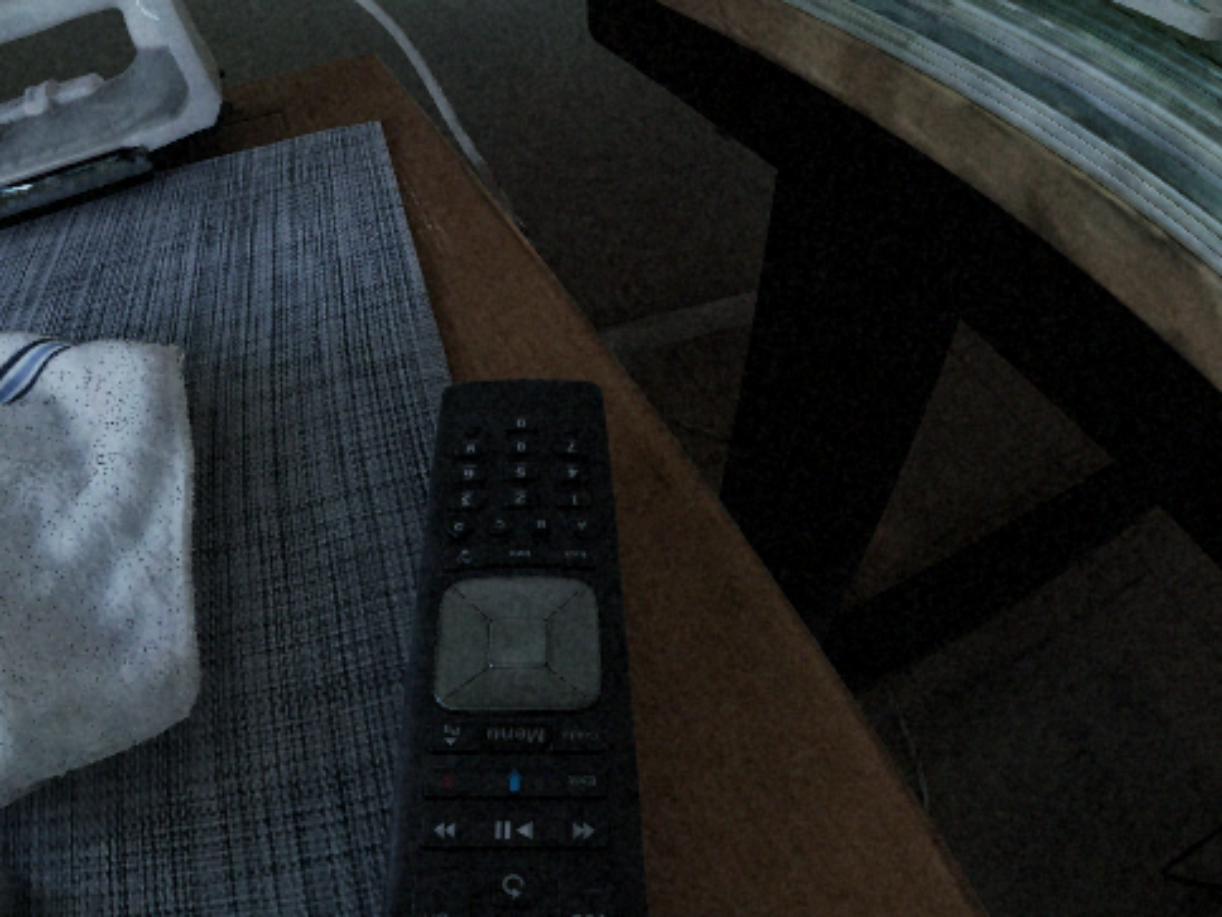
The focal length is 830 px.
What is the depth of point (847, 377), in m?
0.404
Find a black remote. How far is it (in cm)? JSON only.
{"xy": [533, 903], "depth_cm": 13.3}
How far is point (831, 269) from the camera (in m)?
0.385
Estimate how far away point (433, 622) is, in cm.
17.8
